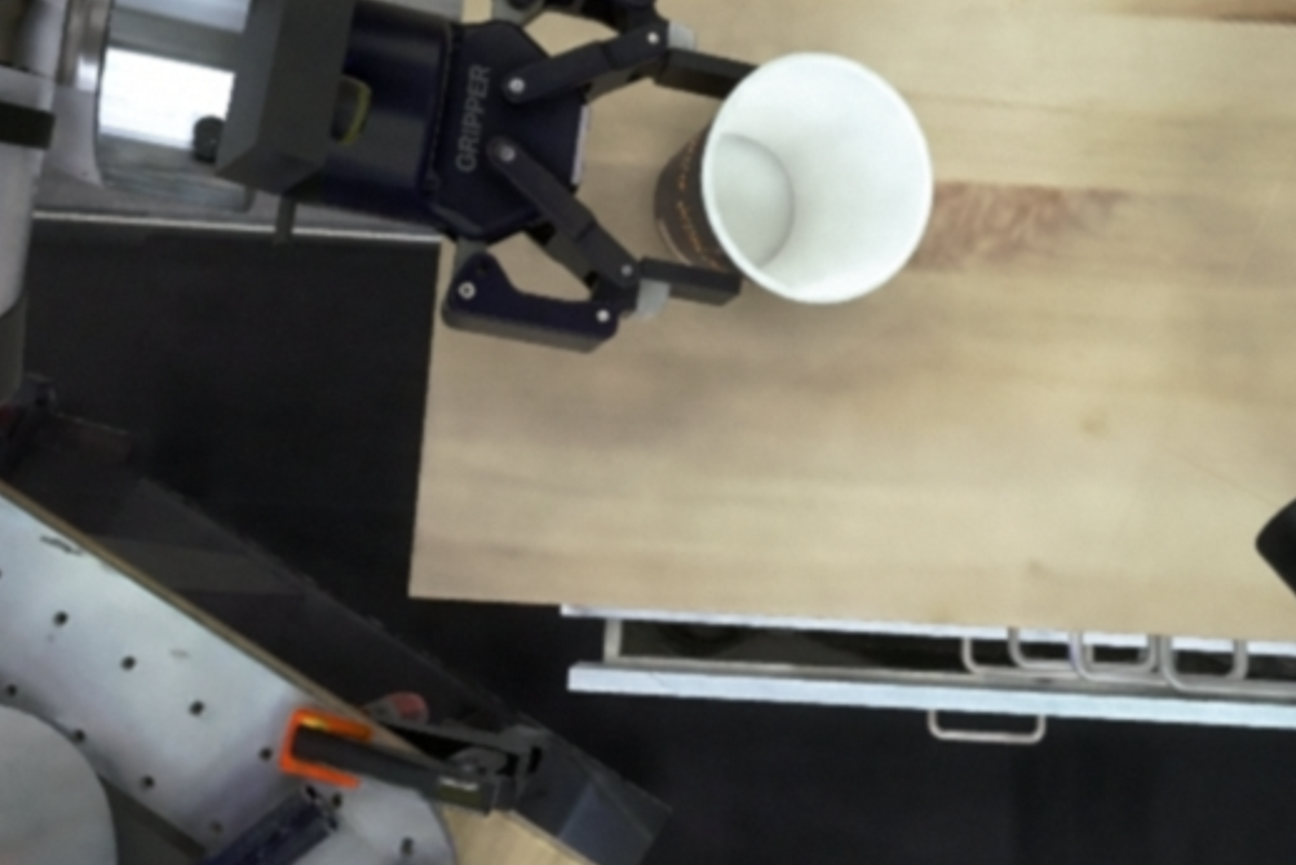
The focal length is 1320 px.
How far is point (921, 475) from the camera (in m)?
0.561
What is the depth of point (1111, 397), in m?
0.569
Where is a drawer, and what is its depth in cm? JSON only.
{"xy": [1217, 688], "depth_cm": 65.8}
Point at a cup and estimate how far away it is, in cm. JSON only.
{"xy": [808, 149], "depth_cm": 54.6}
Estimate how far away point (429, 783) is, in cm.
59.0
